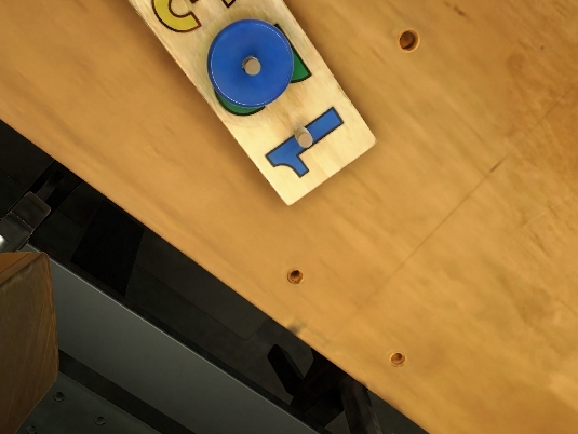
- please estimate depth for the blue disk seen at (256, 94)
Use cm. Tell me briefly.
- Around 29 cm.
- please estimate depth for point (257, 380)
Use cm. Tell me briefly.
- Around 127 cm.
- please estimate depth for point (68, 220)
Use cm. Tell me briefly.
- Around 112 cm.
- please estimate depth for point (213, 306)
Use cm. Tell me briefly.
- Around 107 cm.
- please estimate depth for point (171, 171)
Use cm. Tell me briefly.
- Around 32 cm.
- please estimate depth for point (12, 194)
Use cm. Tell me briefly.
- Around 110 cm.
- What's the distance from my viewpoint to point (364, 35) in cm? Tell me briefly.
- Close to 31 cm.
- For this image, determine the depth of point (50, 201). Use cm. Tell me briefly.
- Looks like 37 cm.
